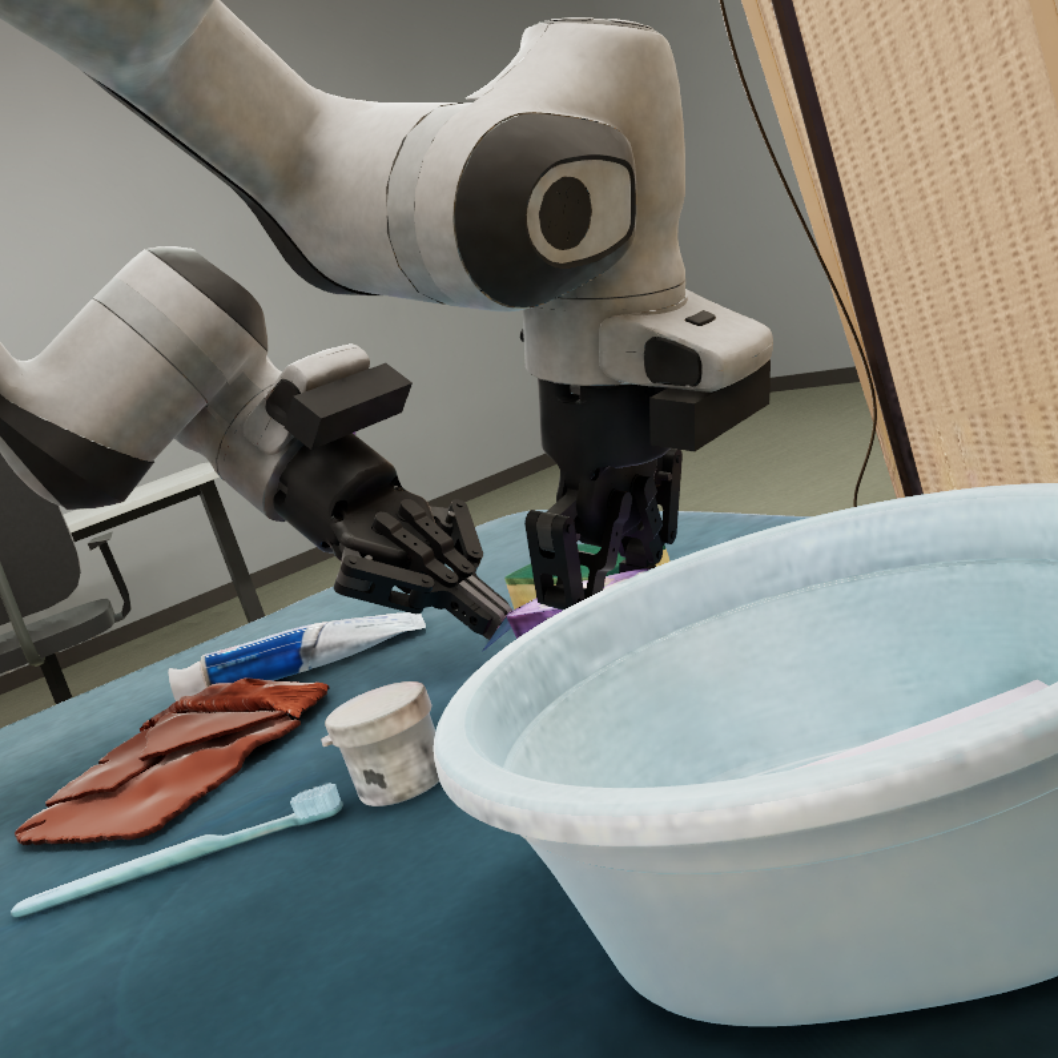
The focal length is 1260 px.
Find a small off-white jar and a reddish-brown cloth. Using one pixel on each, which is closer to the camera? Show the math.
Small off-white jar: pixel (389, 768), depth ≈ 63.1 cm
Reddish-brown cloth: pixel (161, 751), depth ≈ 80.3 cm
Comparison: 63.1 < 80.3
Answer: small off-white jar
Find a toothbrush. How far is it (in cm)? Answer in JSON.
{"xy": [318, 801], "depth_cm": 64.6}
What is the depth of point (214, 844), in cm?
65.4
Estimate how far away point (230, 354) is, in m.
0.795
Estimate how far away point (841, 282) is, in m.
1.758
